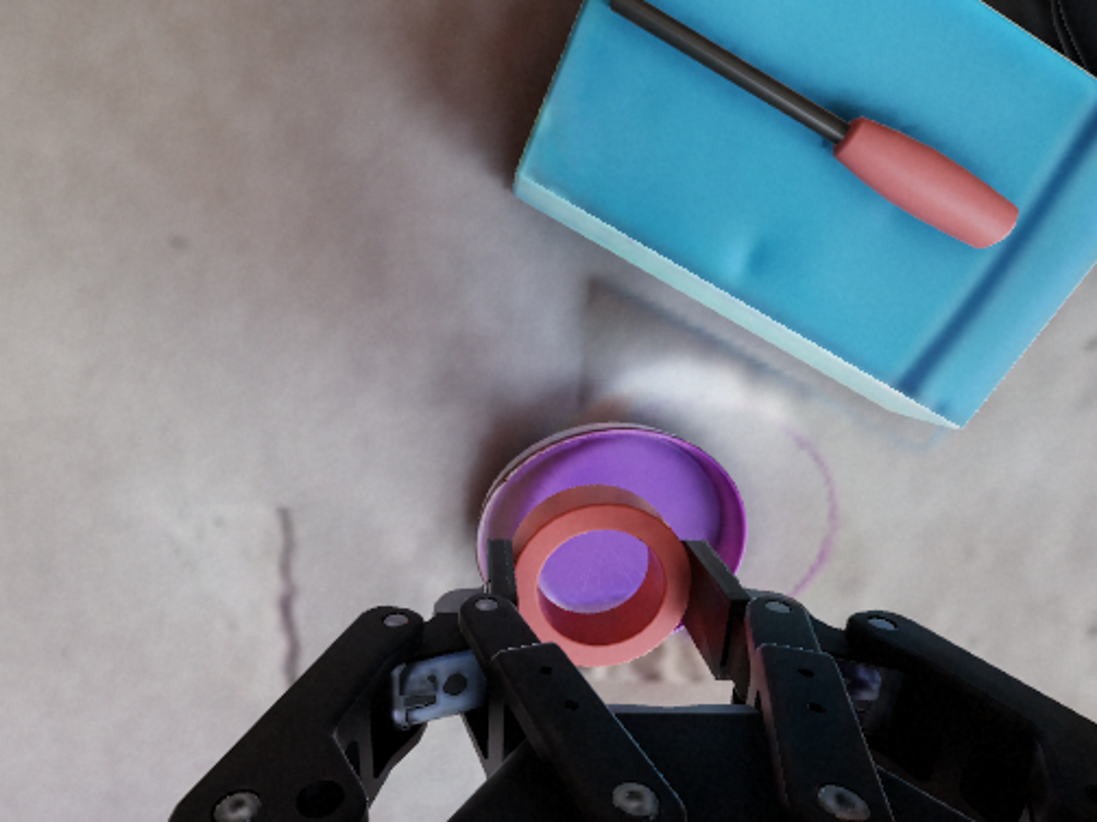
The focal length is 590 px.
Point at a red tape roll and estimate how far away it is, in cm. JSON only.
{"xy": [624, 511], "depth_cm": 15.2}
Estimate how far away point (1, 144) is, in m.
0.185
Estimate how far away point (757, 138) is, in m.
0.157
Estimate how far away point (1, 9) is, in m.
0.175
